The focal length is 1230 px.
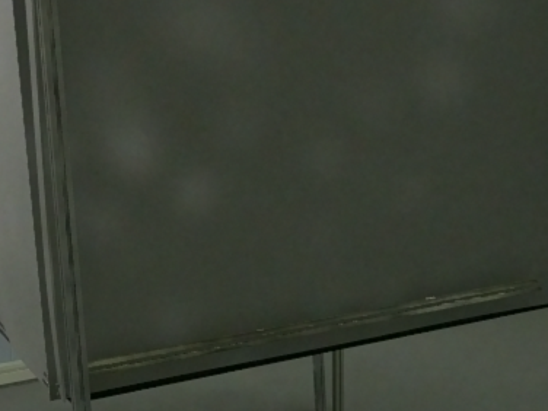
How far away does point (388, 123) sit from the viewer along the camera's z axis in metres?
2.56

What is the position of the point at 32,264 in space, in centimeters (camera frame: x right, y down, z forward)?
(-46.5, 11.4, 236.3)

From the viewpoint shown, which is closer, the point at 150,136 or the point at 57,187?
the point at 57,187

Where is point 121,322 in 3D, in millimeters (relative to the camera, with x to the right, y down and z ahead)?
(-295, 227, 2383)

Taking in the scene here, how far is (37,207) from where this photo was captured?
228.0 cm

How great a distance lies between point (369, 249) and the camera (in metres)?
2.59

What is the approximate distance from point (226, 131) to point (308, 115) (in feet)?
0.59

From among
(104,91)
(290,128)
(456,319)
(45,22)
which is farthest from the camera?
(456,319)

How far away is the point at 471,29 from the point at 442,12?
0.268 feet

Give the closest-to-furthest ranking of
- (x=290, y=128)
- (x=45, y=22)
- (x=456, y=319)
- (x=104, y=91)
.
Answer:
(x=45, y=22) → (x=104, y=91) → (x=290, y=128) → (x=456, y=319)

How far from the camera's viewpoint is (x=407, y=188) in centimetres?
260.9

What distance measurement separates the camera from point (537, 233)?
2.77 meters

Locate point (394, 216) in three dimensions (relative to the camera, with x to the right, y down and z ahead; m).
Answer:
(0.254, 0.023, 2.606)

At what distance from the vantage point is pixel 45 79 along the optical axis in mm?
2168

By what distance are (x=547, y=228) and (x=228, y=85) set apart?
0.85 meters

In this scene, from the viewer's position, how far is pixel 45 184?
7.378ft

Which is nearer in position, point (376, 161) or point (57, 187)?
point (57, 187)

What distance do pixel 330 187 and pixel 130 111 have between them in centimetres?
45.8

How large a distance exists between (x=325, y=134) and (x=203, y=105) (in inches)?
10.81

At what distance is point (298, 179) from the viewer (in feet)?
8.19

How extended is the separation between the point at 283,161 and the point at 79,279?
495mm

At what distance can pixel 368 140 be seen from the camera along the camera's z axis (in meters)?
2.55
